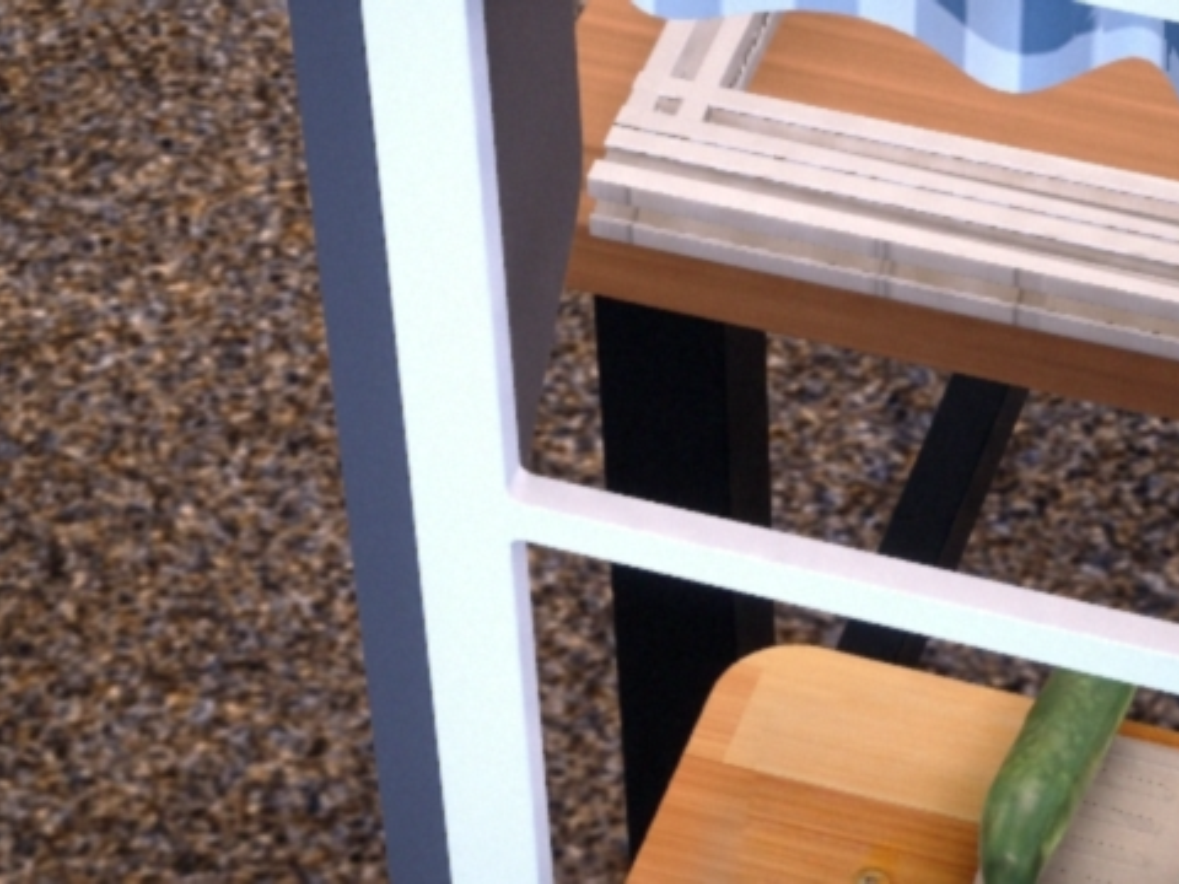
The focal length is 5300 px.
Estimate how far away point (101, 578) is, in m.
1.921
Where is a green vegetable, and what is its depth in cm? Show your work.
Location: (1023, 811)
Endpoints: (1004, 756), (1085, 796)
Size in the image = √((1085 − 1004)² + (796 − 756)²) = 90 px
True size ≈ 1.9 cm
Depth = focal length × true size ÷ size in the image = 5300 × 1.9 ÷ 90 = 111.9 cm
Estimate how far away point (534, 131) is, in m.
0.758
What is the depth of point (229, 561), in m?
1.925
